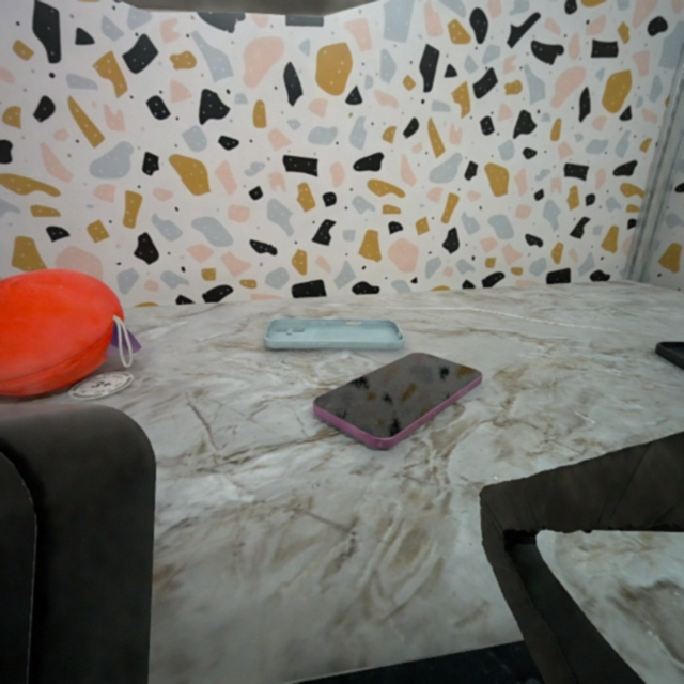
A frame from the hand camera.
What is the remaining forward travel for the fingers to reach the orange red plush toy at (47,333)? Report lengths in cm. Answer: Roughly 18.4 cm.
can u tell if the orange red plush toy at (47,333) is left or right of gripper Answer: Left.
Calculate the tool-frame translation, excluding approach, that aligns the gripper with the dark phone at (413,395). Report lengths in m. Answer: Right by 0.065 m, then up by 0.017 m.
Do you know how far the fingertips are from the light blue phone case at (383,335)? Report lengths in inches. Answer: Roughly 13.9 in.
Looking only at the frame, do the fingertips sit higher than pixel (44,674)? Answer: Yes.
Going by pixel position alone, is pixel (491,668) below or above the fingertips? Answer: Below.
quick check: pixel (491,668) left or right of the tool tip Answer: Right.
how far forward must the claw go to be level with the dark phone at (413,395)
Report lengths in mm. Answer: Roughly 196 mm.
